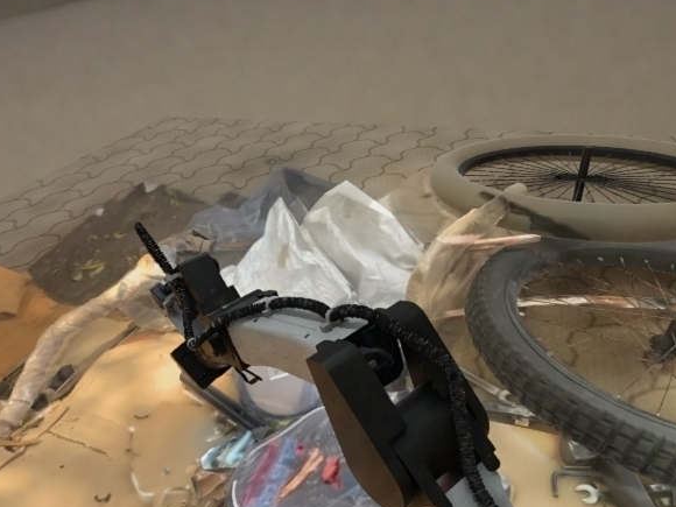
**Estimate the camera's range to the spot at x=382, y=215.
A. 2.147 metres B. 0.994 metres C. 0.460 metres D. 0.213 metres**
B

**Under 3 metres from the camera, the spot at x=528, y=86?
A. Yes B. No**
A

**What's the z-distance of the spot at x=41, y=505 from the camera?
A. 0.206 metres B. 0.304 metres C. 0.661 metres D. 0.448 metres**
C

**Figure out whether the spot at x=643, y=437 or the spot at x=233, y=395 is nearer the camera.
A. the spot at x=643, y=437 B. the spot at x=233, y=395**
A

**Roughly how far is the spot at x=485, y=487 from the spot at x=233, y=395 in the actual scene?
A. 0.574 metres B. 0.956 metres**
A

**What is the distance between the camera and the spot at x=485, y=487?
A. 0.323 metres B. 0.545 metres**
A

